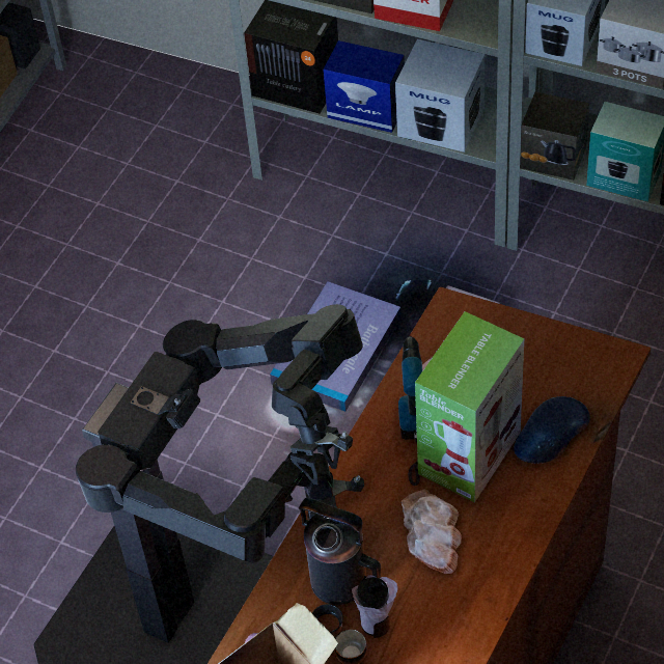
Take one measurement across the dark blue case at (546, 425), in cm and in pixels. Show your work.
Physical size ~ 12.4 cm
Edges: (532, 413), (567, 445)
Size in pixels = sqrt((567 - 532)**2 + (445 - 413)**2) = 47 px
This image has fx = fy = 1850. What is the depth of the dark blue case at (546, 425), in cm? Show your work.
Distance from the camera = focal length * physical size / size in pixels = 1850 * 12.4 / 47 = 488.1 cm
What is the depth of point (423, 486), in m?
4.549
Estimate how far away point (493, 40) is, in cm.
560.5
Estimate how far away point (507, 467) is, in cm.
456.8
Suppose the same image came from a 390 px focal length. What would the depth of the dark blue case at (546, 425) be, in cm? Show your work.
Distance from the camera = focal length * physical size / size in pixels = 390 * 12.4 / 47 = 102.9 cm
